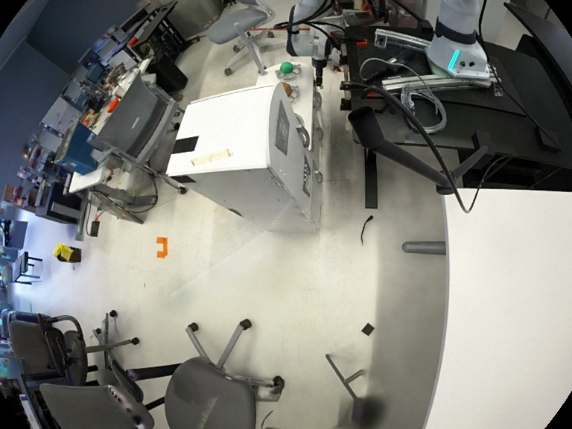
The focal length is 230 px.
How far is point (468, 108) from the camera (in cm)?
50.4
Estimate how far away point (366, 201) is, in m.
1.192
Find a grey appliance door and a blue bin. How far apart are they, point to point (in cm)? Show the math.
Grey appliance door: pixel (315, 208), depth ≈ 102.8 cm
Blue bin: pixel (71, 159), depth ≈ 97.7 cm
Gap across the image ≈ 151.3 cm
Depth gap = 102.8 - 97.7 = 5.1 cm
Distance = √(gap across the image² + depth gap²) = √(151.3² + 5.1²) = 151.4 cm
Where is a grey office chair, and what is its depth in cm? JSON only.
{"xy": [192, 392], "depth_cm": 70.0}
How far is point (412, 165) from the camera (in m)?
0.235
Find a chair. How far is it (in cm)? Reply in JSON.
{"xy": [135, 109], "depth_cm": 101.2}
